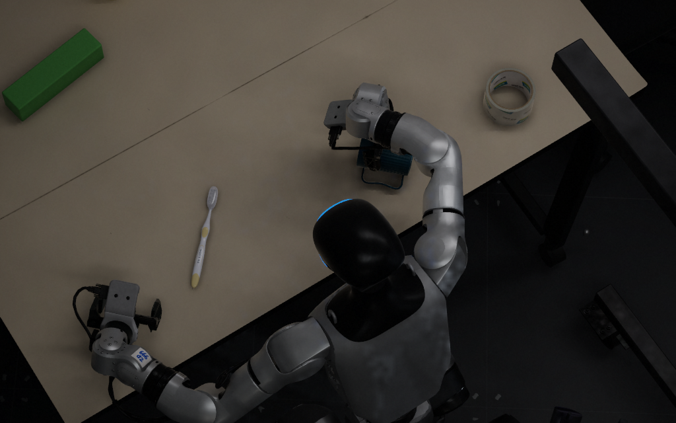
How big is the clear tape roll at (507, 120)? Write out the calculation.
Real span: about 10.4 cm
Edge pixels: (504, 125), (514, 68)
Apparent span = sqrt((514 - 504)^2 + (125 - 68)^2) = 58 px
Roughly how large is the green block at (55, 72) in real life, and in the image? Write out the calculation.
Real span: about 20.0 cm
Edge pixels: (9, 109), (97, 40)
Apparent span = sqrt((97 - 9)^2 + (109 - 40)^2) = 112 px
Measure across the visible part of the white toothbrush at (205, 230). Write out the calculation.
Real span: about 18.9 cm
Edge pixels: (194, 288), (214, 186)
Apparent span = sqrt((214 - 194)^2 + (288 - 186)^2) = 104 px
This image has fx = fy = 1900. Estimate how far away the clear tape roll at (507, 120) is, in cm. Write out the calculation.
Distance = focal length * real span / apparent span = 1900 * 10.4 / 58 = 340.7 cm
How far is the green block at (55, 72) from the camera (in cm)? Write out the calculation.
Distance = focal length * real span / apparent span = 1900 * 20.0 / 112 = 339.3 cm
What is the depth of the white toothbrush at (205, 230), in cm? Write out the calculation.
Distance = focal length * real span / apparent span = 1900 * 18.9 / 104 = 345.3 cm
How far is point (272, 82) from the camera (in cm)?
344.4
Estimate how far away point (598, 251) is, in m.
4.17
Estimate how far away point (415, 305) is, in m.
2.94
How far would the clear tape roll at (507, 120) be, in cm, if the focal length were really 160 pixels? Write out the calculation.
Distance = focal length * real span / apparent span = 160 * 10.4 / 58 = 28.7 cm
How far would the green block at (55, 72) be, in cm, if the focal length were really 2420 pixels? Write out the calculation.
Distance = focal length * real span / apparent span = 2420 * 20.0 / 112 = 432.1 cm
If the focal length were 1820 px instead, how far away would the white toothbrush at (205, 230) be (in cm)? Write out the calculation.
Distance = focal length * real span / apparent span = 1820 * 18.9 / 104 = 330.8 cm
